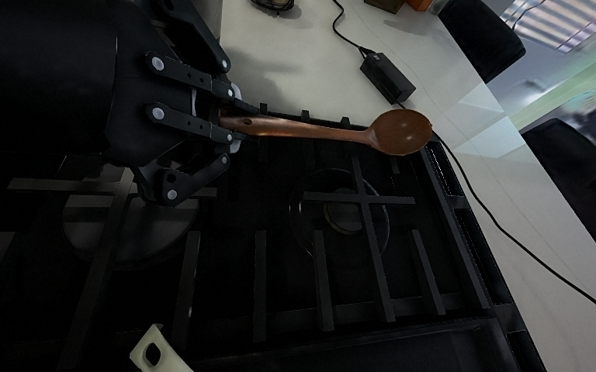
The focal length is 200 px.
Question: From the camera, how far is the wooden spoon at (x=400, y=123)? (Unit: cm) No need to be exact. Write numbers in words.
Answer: Twenty-eight centimetres.

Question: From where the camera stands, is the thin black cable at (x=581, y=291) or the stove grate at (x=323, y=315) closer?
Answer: The stove grate.

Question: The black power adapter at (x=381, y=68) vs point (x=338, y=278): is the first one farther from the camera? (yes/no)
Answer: Yes.

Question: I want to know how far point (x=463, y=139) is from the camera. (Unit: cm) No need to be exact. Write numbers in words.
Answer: Forty-one centimetres.

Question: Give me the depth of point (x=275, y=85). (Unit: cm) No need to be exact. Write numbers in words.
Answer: Thirty-four centimetres.

